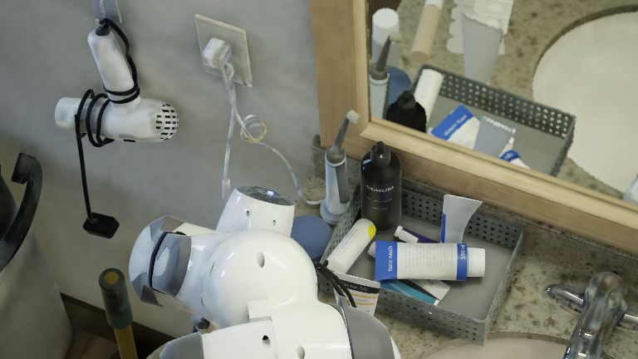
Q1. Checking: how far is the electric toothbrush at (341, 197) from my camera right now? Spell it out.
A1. two hundred nine centimetres

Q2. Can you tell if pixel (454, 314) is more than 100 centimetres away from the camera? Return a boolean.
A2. true

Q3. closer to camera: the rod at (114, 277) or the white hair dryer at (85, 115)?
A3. the white hair dryer

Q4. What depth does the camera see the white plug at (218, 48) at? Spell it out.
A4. two hundred three centimetres

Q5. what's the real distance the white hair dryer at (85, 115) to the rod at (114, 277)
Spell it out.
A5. forty-seven centimetres

